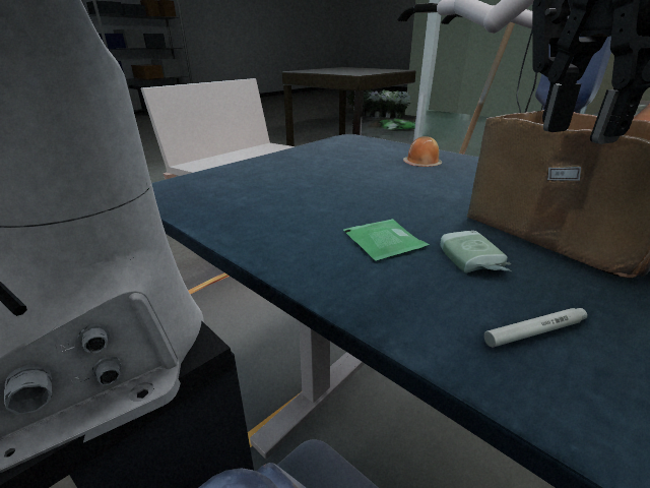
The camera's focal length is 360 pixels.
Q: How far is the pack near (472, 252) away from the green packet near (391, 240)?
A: Around 10.9 cm
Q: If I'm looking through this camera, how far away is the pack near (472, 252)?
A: Around 45.5 cm
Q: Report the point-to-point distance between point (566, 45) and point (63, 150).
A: Around 35.4 cm
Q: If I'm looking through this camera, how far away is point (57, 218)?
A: Around 21.8 cm
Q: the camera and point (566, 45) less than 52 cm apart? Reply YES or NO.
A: YES
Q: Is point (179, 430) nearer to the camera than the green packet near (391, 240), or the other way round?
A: Point (179, 430)
